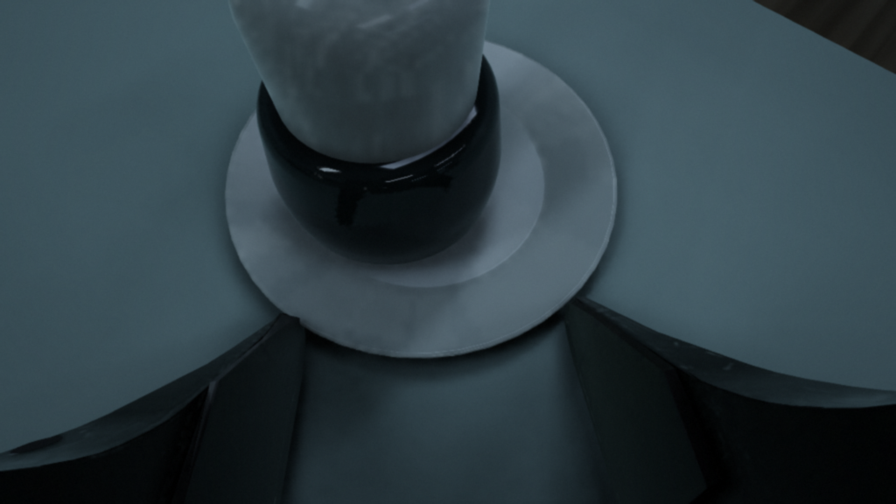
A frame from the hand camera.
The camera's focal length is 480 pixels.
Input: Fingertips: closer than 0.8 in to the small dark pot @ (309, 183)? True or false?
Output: false
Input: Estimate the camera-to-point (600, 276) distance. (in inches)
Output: 6.4
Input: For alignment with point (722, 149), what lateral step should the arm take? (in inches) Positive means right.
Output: 4.5
